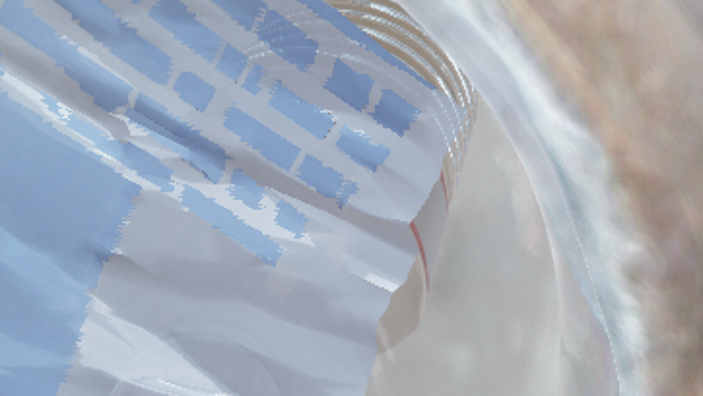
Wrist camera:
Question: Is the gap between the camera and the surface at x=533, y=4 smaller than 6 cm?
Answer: no

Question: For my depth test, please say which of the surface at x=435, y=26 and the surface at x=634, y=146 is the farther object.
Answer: surface at x=435, y=26

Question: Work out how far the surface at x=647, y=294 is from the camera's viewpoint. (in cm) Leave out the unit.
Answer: 15.6

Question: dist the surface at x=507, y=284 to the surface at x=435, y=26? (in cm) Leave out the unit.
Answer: 11.9

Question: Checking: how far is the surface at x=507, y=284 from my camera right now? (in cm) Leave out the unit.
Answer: 29.6

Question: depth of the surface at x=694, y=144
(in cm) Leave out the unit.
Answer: 16.0

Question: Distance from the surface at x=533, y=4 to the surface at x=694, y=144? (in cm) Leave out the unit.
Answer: 2.7

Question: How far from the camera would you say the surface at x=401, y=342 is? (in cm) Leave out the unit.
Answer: 28.7

